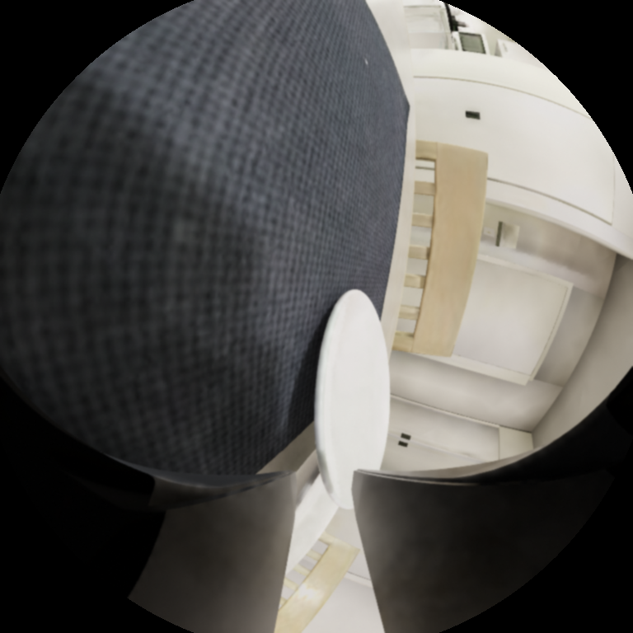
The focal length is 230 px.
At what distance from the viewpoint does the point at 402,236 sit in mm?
267

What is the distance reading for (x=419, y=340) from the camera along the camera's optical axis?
456mm

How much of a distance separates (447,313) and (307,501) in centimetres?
41.1

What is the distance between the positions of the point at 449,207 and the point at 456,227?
3.9 centimetres

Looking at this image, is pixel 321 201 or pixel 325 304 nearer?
pixel 321 201

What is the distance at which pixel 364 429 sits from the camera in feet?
0.50

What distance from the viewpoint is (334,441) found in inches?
4.17

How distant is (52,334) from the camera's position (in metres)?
0.02

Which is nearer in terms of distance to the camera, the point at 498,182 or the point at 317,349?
the point at 317,349

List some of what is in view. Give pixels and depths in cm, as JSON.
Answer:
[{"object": "small white plate", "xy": [363, 433], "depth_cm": 14.9}]

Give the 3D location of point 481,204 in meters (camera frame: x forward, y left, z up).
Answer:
(0.305, -0.289, 0.196)

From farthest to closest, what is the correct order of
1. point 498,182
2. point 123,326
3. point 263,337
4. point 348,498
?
point 498,182 → point 348,498 → point 263,337 → point 123,326

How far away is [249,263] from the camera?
64 mm

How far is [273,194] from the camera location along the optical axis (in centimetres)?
6.4

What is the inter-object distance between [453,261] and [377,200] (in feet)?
1.03

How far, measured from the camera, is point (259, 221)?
0.06 meters

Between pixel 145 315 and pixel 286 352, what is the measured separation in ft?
0.20

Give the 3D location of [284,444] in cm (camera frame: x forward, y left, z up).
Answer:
(11.2, 1.7, -6.9)
